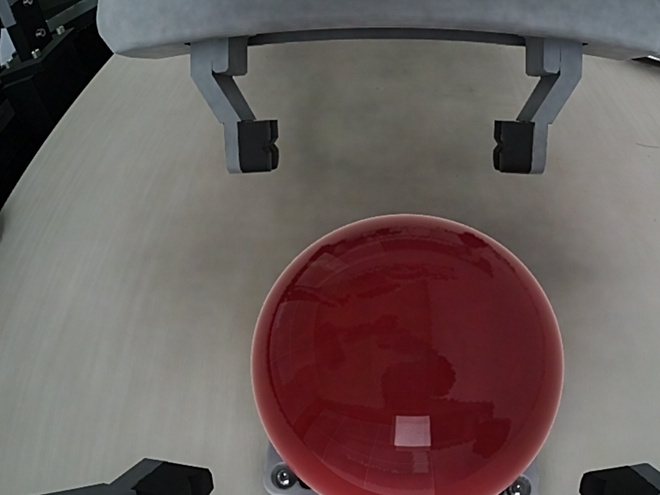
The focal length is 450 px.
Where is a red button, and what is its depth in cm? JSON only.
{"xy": [401, 310], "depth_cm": 9.6}
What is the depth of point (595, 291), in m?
0.19
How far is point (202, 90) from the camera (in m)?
0.13
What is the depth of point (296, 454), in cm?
9.8
